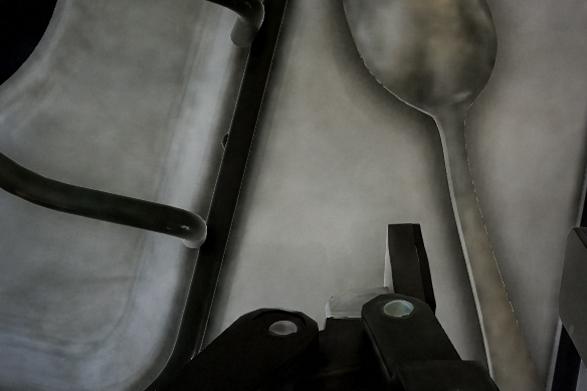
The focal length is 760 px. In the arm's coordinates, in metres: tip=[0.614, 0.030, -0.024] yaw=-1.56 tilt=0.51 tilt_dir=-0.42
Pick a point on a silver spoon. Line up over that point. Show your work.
Silver spoon: pixel (437, 48)
Where the gripper would land: (417, 270)
Error right in the picture ≈ -0.001 m
Error up in the picture ≈ 0.058 m
Picture right, in the arm's axes = (cos(yaw), sin(yaw)) = (cos(-1.56), sin(-1.56)) = (0.011, -1.000)
Picture up, in the arm's axes = (-sin(yaw), cos(yaw)) = (1.000, 0.011)
Move = error right · picture right + error up · picture up = -0.001 · (0.011, -1.000) + 0.058 · (1.000, 0.011) = (0.058, 0.002) m
New position = tip + move = (0.614, 0.030) + (0.058, 0.002) = (0.672, 0.032) m
Length of the move = √(0.058² + 0.002²) = 0.058 m
Lined up before moving (within 0.02 m)? 0.058 ≥ 0.02, so no
